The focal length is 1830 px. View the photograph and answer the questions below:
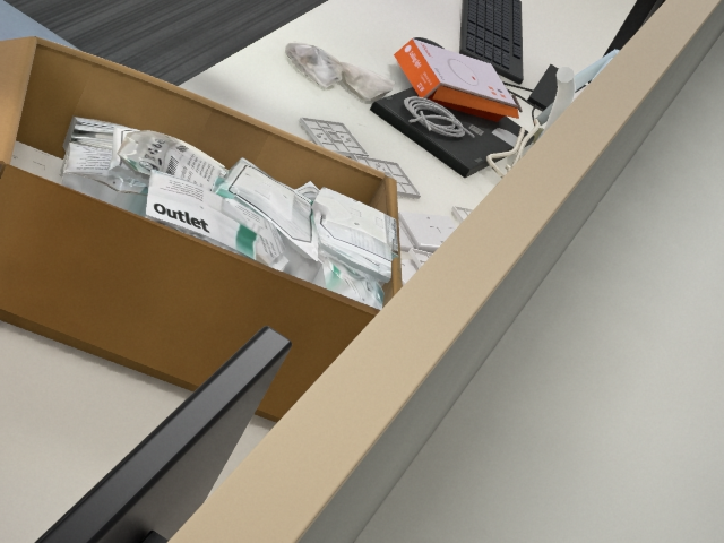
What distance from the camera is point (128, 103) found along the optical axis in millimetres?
2341

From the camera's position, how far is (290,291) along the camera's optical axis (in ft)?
6.765

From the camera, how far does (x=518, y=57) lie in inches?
140.25

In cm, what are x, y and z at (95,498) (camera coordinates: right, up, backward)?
(-18.2, -15.5, -124.8)

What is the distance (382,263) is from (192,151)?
0.271 meters

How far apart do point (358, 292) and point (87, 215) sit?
341 millimetres

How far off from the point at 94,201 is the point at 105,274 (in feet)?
0.287

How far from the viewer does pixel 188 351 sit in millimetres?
2083

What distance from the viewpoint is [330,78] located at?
306.1 cm

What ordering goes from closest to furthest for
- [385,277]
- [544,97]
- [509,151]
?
1. [385,277]
2. [509,151]
3. [544,97]

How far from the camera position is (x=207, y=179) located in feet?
7.182

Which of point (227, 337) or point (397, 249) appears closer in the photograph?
point (227, 337)

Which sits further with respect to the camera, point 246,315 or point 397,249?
point 397,249

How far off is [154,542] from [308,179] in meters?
1.057

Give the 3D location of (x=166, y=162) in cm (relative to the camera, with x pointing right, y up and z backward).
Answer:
(-23.1, 12.9, -216.2)

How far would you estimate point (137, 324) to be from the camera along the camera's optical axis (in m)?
2.064

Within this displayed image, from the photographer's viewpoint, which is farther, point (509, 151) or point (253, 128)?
point (509, 151)

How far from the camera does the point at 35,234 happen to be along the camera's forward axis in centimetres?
201.0

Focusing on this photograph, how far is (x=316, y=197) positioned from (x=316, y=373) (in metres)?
0.323

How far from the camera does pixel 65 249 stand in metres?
2.020

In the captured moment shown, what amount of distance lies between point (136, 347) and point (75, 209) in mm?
181

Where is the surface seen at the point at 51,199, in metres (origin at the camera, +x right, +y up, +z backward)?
(-0.338, 0.078, -1.995)

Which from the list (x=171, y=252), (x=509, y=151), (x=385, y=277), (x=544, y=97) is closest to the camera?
(x=171, y=252)
